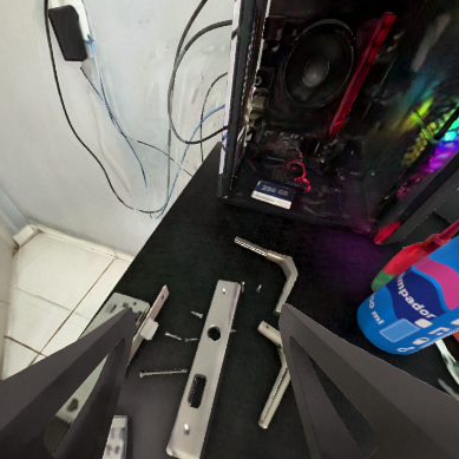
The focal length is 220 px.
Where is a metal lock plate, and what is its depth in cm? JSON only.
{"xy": [189, 448], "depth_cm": 19.5}
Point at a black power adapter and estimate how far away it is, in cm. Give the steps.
Pixel: (65, 33)
Edge pixels: (55, 36), (89, 30)
Size in the image = √((89 - 55)² + (36 - 30)²) = 35 px
Real size ≈ 7.3 cm
Depth = focal length · real size / size in the image = 220 · 7.3 / 35 = 45.9 cm
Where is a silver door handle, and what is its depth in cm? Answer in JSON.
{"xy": [290, 274], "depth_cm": 29.7}
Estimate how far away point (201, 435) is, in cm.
20.0
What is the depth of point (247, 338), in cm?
26.2
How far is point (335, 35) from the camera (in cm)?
28.6
